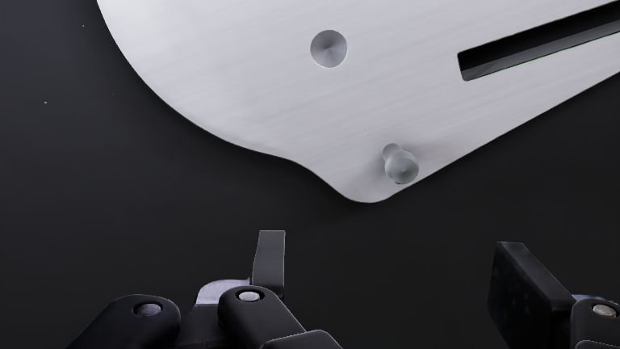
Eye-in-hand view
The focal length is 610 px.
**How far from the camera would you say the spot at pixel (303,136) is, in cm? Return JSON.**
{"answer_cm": 22.2}

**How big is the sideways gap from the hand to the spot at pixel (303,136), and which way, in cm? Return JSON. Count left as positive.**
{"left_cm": 2.1}

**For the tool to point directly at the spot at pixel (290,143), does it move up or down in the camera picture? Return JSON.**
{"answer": "up"}

